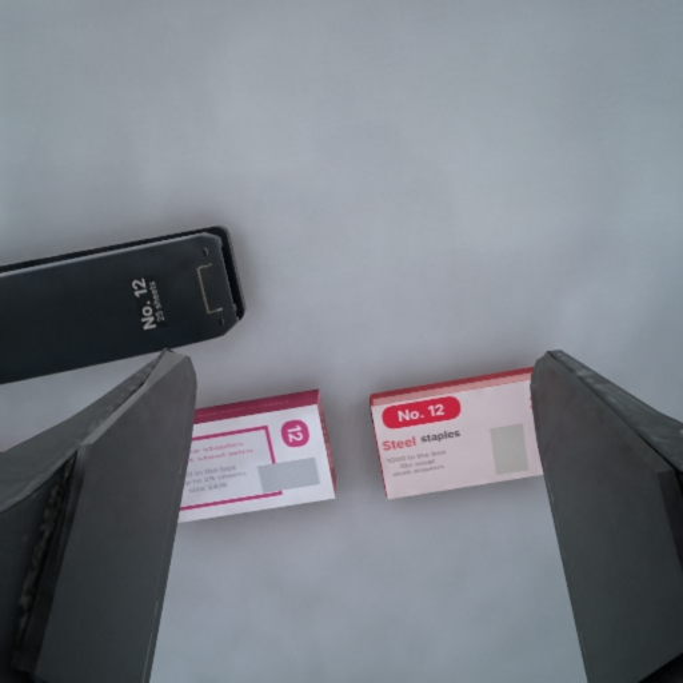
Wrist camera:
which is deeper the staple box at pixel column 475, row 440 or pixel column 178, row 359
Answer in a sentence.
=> The staple box at pixel column 475, row 440 sits farther back.
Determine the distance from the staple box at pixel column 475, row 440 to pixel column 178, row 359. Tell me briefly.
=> About 13.8cm.
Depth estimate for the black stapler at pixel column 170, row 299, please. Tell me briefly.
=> Close to 21.4cm.
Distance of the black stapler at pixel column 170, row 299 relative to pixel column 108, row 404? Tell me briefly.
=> ~10.4cm
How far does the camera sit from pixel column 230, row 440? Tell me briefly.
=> Roughly 24.6cm from the viewpoint.
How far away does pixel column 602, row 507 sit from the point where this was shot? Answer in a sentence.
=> I'd say 10.9cm.
